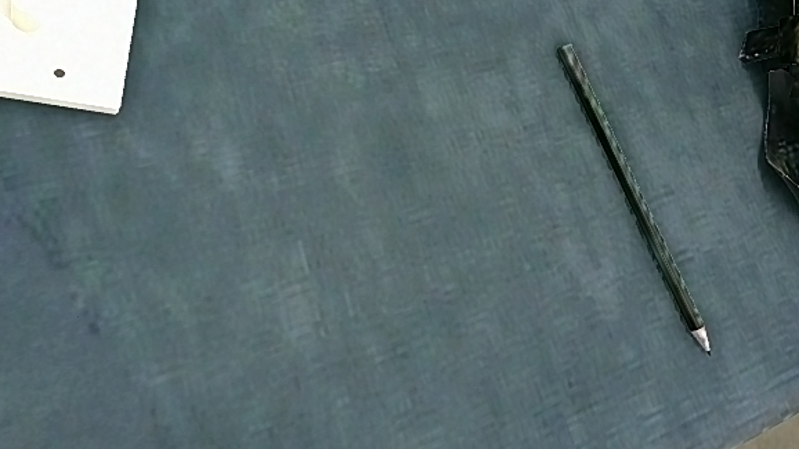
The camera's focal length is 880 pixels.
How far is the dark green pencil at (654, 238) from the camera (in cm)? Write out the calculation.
True span ~ 17.8 cm
Edge pixels: (563, 45), (710, 355)
Apparent span = sqrt((710 - 563)**2 + (355 - 45)**2) = 343 px
Depth = focal length * true span / apparent span = 880 * 17.8 / 343 = 45.7 cm
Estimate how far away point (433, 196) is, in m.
0.412
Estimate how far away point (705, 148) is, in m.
0.491
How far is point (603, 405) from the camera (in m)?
0.427
